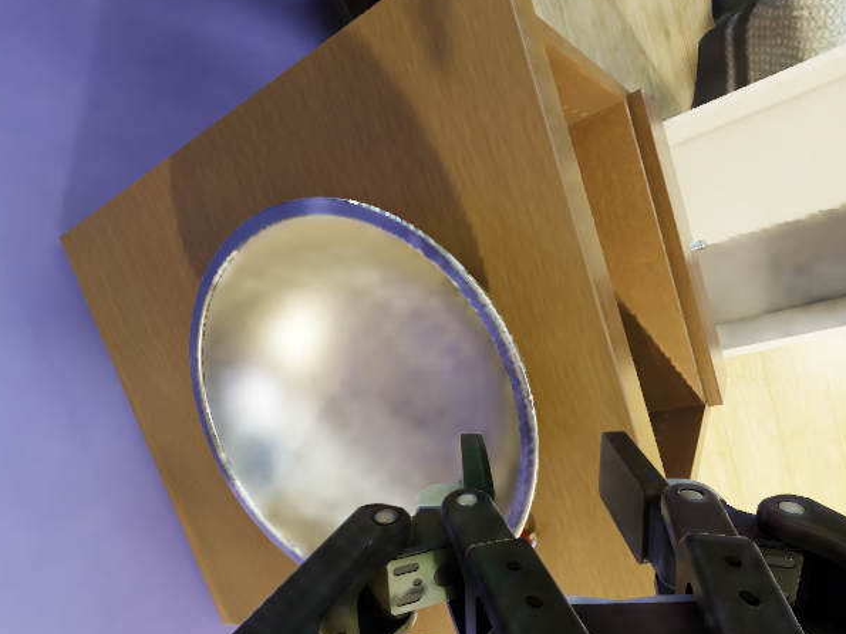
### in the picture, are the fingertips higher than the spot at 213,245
No.

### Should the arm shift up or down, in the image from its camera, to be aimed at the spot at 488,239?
Head up to aim at the spot at 488,239.

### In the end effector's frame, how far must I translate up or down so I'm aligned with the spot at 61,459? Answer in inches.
You'd move 4.5 in down.

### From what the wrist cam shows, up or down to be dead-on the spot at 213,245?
Up, in its own frame.

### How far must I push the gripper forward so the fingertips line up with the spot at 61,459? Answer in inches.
About 9.4 in, forward only.

